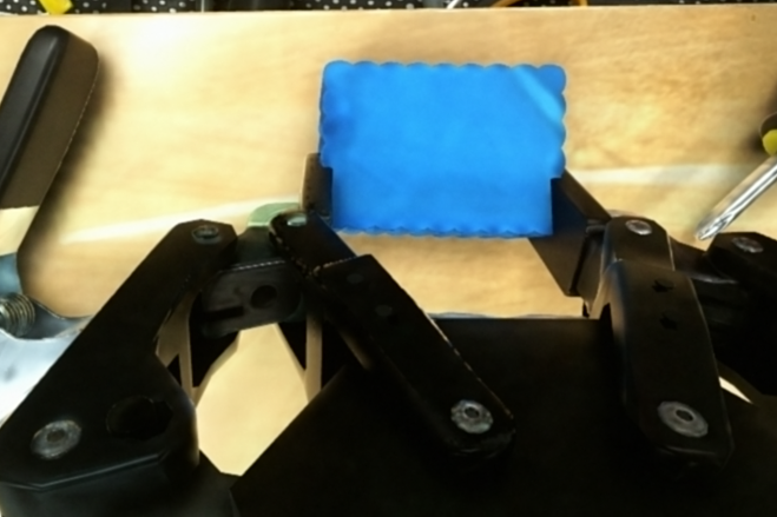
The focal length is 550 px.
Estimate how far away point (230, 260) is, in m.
0.11
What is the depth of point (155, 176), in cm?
17.9
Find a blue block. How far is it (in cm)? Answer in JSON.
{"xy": [429, 132], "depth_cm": 14.2}
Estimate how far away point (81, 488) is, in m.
0.06
